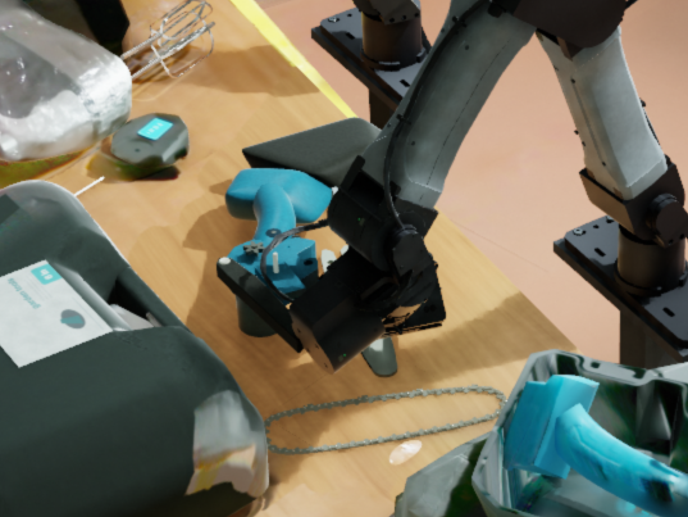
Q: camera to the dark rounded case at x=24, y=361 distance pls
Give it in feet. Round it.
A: Around 8 ft.
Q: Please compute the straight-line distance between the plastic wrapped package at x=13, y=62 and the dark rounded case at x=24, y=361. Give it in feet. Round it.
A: That's roughly 2 ft.
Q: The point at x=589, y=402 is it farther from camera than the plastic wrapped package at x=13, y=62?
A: No
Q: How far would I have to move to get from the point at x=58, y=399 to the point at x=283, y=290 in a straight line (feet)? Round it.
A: Looks like 1 ft.
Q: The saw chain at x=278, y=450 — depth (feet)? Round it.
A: Roughly 8 ft from the viewpoint.
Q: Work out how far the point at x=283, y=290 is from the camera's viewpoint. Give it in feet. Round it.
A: Roughly 8 ft.
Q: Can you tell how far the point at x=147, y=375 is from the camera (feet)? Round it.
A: Around 8 ft.
